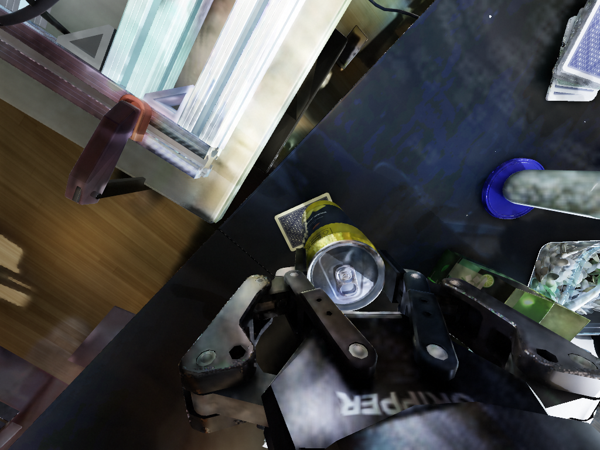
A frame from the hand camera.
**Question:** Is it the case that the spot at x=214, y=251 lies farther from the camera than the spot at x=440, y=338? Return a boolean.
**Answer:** True

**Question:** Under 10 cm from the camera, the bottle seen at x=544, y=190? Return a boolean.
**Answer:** False

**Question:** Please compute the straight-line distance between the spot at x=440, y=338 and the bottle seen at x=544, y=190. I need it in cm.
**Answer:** Around 31.2 cm

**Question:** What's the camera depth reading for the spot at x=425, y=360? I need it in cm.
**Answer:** Around 6.6 cm

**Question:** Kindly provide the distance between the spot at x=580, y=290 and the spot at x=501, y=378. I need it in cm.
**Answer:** Around 45.5 cm

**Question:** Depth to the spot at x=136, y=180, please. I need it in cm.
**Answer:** Around 23.8 cm

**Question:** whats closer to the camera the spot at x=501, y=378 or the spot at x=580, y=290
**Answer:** The spot at x=501, y=378

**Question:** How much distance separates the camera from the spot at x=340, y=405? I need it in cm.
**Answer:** Around 5.8 cm

